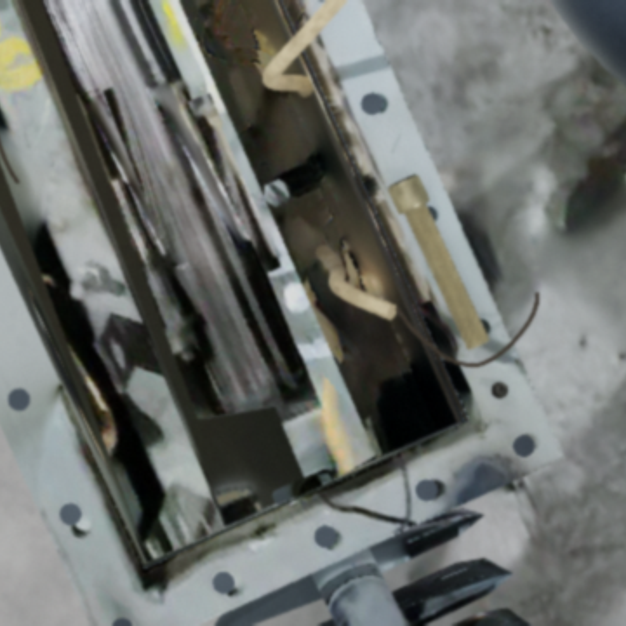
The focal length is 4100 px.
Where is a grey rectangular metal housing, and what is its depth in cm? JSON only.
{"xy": [258, 562], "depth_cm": 268.1}
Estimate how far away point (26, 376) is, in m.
2.688
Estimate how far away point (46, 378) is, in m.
2.688
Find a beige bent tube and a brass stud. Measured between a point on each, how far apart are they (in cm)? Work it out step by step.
Beige bent tube: at (289, 80), depth ≈ 271.3 cm
Brass stud: at (458, 305), depth ≈ 266.5 cm
Gap across the image ≈ 18.4 cm
Depth gap = 271.3 - 266.5 = 4.8 cm
Total distance = sqrt(gap across the image^2 + depth gap^2) = sqrt(18.4^2 + 4.8^2) = 19.0 cm
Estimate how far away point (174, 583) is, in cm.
268.2
